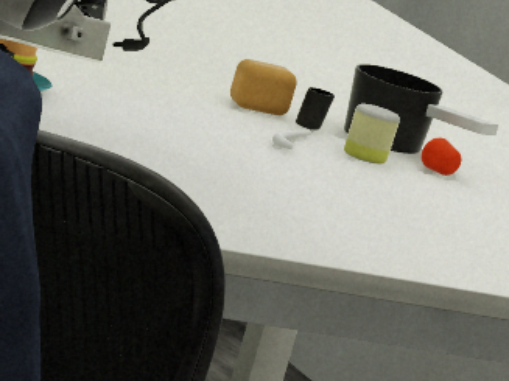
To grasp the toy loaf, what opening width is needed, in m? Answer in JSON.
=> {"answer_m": 0.06}
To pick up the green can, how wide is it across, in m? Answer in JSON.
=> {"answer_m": 0.05}
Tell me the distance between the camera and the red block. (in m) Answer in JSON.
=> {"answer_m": 3.65}
